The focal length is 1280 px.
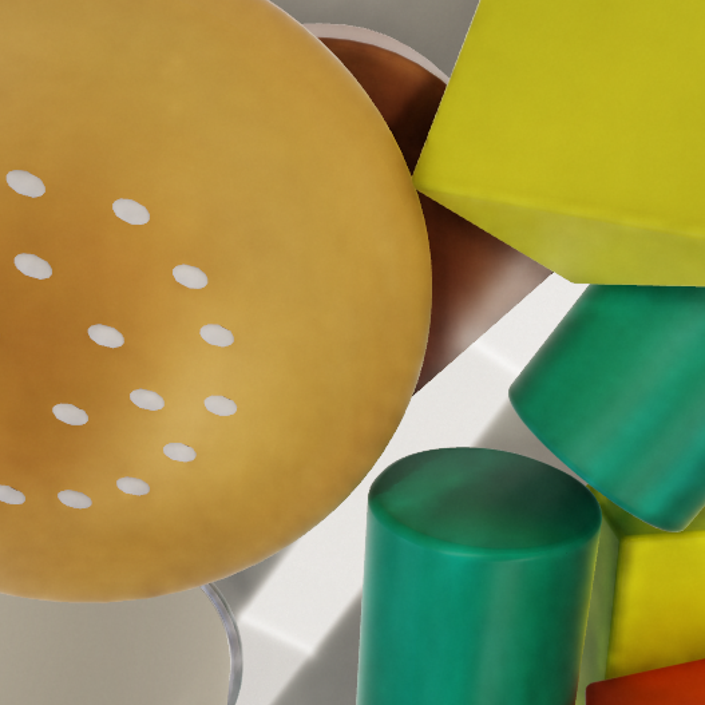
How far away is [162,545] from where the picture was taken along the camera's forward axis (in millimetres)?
141

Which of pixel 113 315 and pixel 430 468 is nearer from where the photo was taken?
pixel 113 315

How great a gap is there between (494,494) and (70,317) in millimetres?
59

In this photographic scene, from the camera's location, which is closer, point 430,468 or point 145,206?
point 145,206

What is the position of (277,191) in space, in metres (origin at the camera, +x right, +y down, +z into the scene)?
(-0.007, -0.015, 0.128)

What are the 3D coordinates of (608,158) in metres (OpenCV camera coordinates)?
(0.025, -0.019, 0.127)

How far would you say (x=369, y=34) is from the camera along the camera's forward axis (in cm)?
14.9

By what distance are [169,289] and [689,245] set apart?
0.050m

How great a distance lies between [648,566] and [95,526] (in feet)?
0.236

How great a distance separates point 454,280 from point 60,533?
53mm

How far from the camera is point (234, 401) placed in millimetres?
133

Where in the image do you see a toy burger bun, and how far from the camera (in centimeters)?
(10,335), 12.7 centimeters

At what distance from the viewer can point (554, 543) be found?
14.8 centimetres

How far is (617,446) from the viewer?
5.75 inches

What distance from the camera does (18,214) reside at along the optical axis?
12.4cm

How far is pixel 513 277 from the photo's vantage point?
0.507 ft

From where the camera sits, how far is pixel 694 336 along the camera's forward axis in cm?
14.3
